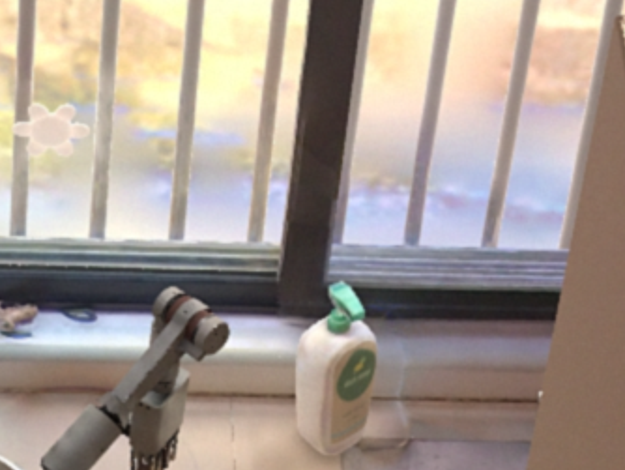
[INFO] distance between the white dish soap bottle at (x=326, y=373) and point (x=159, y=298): 1.1 ft
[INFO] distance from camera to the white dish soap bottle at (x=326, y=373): 14.6 ft
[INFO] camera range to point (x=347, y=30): 14.1 ft
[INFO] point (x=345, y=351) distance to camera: 14.5 ft
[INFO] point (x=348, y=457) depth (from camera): 15.0 ft
